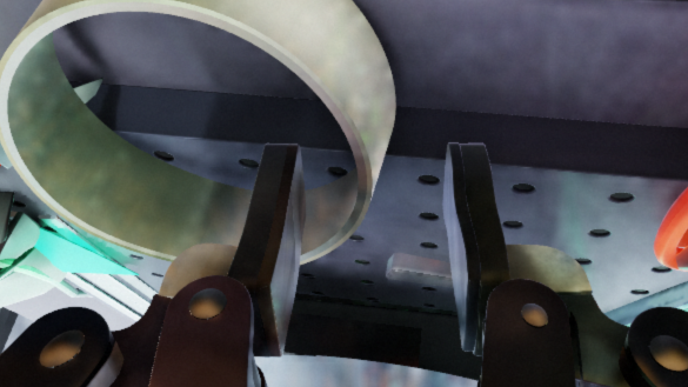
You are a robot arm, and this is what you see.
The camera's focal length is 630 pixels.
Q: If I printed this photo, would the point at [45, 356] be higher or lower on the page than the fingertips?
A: In the photo, the point at [45, 356] appears lower than the fingertips.
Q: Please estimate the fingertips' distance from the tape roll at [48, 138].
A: The fingertips are 0.081 m from the tape roll.
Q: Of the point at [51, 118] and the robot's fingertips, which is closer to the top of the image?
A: The point at [51, 118] is nearer the top of the image than the robot's fingertips.
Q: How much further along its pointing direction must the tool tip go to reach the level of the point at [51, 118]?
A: About 0.022 m, forward only.
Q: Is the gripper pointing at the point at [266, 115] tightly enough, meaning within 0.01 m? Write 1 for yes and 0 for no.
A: 0
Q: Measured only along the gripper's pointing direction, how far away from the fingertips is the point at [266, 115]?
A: Around 0.037 m to go.
